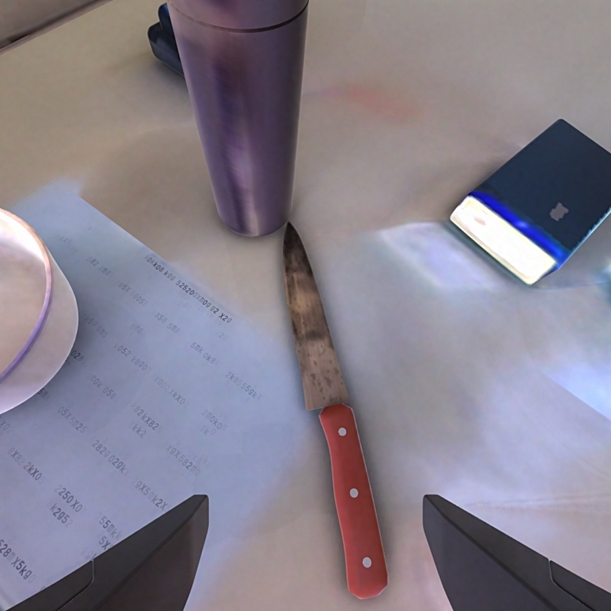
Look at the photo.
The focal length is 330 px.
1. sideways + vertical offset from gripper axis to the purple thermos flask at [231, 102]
left 3.9 centimetres / up 16.0 centimetres
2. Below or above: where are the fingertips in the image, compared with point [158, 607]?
above
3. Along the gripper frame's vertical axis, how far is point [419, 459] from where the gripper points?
down 4.6 centimetres
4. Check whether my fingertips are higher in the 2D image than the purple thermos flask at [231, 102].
no
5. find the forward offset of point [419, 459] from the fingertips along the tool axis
approx. 12.6 centimetres
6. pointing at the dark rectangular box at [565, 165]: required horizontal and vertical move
right 22.6 centimetres / up 18.0 centimetres
